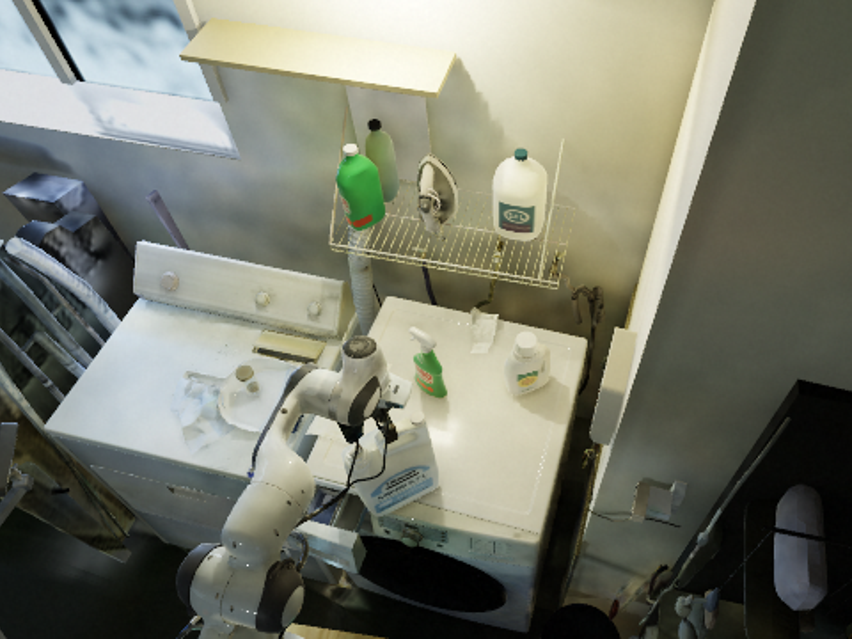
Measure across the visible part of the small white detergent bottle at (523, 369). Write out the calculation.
Real size ≈ 13.7 cm
Edges: (504, 375), (549, 363)
Size in the image = √((549 - 504)² + (375 - 363)²) = 47 px
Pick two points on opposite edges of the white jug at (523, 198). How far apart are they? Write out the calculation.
Real size ≈ 15.0 cm
Edges: (493, 198), (546, 198)
Size in the image = 546 - 493 = 53 px
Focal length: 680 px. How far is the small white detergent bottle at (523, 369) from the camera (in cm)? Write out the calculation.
Depth = focal length × real size / size in the image = 680 × 13.7 / 47 = 198.2 cm
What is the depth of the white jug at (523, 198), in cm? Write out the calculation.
Depth = focal length × real size / size in the image = 680 × 15.0 / 53 = 192.5 cm
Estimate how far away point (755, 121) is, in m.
0.713
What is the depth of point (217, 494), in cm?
213.5
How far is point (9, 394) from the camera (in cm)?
208.6
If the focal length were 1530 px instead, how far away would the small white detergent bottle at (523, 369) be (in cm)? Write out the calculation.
Depth = focal length × real size / size in the image = 1530 × 13.7 / 47 = 446.0 cm
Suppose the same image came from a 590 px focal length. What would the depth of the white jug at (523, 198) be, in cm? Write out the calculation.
Depth = focal length × real size / size in the image = 590 × 15.0 / 53 = 167.0 cm
